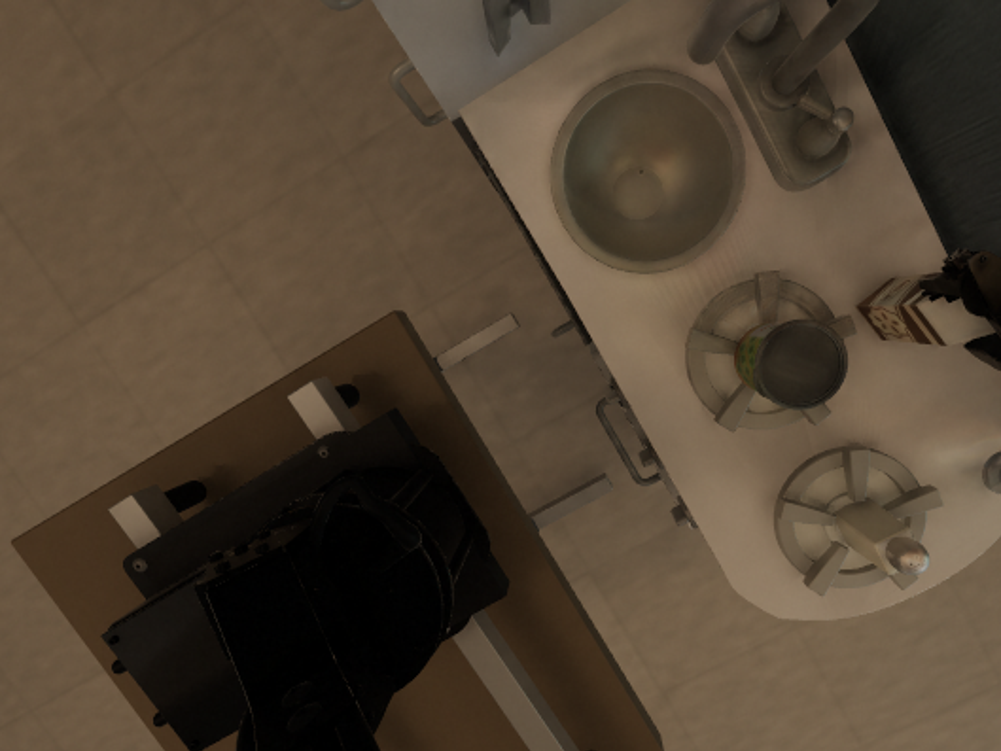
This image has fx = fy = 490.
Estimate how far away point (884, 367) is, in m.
0.42
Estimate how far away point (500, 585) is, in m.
0.30
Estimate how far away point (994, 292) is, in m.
0.28
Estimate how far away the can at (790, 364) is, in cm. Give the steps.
Actual size ≈ 6.2 cm
Edges: (790, 321), (790, 408)
Size in the image = 408 − 321 = 87 px
Distance from the camera = focal length × actual size / size in the image = 490 × 6.2 / 87 = 34.9 cm
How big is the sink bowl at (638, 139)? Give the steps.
Actual size ≈ 16.3 cm
Edges: (648, 70), (648, 274)
Size in the image = 274 − 70 = 204 px
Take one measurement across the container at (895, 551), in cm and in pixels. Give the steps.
Actual size ≈ 4.0 cm
Edges: (866, 558), (896, 519)
Size in the image = √((896 − 866)² + (558 − 519)²) = 49 px
